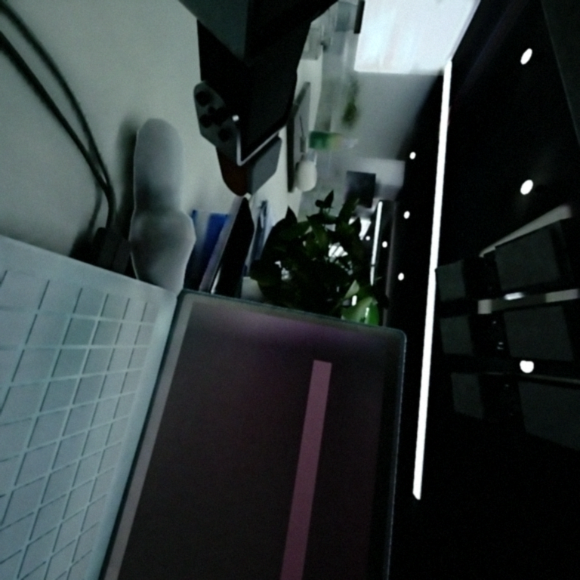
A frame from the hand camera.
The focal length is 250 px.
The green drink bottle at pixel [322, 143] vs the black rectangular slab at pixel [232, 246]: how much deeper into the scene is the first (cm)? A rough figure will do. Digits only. 86
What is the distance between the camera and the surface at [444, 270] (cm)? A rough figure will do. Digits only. 19
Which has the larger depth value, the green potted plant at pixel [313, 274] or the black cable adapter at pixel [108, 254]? green potted plant
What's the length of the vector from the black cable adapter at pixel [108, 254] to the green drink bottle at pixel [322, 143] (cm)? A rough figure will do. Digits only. 122
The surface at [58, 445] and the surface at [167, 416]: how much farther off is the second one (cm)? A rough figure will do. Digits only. 7
